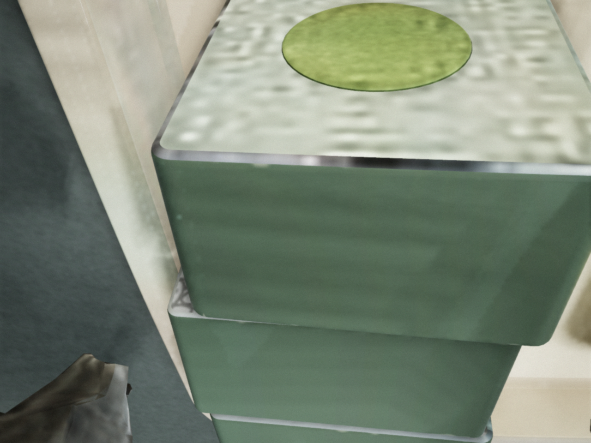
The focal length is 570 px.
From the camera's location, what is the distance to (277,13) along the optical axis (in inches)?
2.41

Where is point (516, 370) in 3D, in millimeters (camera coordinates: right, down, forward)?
(49, 33, 126)

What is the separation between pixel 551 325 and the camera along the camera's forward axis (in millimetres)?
52

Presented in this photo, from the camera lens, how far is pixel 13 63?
8.5cm

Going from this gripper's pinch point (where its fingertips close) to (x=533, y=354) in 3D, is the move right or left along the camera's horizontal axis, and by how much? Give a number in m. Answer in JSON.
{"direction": "right", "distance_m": 0.041}

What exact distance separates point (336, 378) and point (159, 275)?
43mm

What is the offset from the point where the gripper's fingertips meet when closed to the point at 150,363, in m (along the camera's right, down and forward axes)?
(-0.045, 0.014, 0.062)

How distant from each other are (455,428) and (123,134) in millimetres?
57

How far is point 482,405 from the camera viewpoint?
0.212ft

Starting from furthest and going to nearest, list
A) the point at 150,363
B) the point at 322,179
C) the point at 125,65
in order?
1. the point at 150,363
2. the point at 125,65
3. the point at 322,179

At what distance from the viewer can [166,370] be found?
14.3 cm

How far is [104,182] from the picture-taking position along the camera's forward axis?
0.273ft

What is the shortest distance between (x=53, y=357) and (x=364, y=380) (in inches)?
4.18

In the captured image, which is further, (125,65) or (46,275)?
(46,275)

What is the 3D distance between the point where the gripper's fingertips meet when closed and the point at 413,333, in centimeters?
2.7

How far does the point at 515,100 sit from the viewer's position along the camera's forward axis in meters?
0.05

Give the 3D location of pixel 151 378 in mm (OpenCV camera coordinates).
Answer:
(-37, 41, 146)

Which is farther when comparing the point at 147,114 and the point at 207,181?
the point at 147,114

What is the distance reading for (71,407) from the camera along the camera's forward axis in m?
0.06

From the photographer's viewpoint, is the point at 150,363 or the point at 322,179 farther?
the point at 150,363

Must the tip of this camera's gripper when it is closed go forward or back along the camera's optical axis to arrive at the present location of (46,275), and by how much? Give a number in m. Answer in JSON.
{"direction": "forward", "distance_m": 0.040}

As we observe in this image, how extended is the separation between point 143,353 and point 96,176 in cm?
6.8

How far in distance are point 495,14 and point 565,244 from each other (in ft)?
0.09

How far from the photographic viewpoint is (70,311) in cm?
12.8

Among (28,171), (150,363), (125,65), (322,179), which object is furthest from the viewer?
(150,363)

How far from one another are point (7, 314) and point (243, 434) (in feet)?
0.27

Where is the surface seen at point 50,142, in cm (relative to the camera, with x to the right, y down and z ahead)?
(-4.1, -1.3, 9.5)
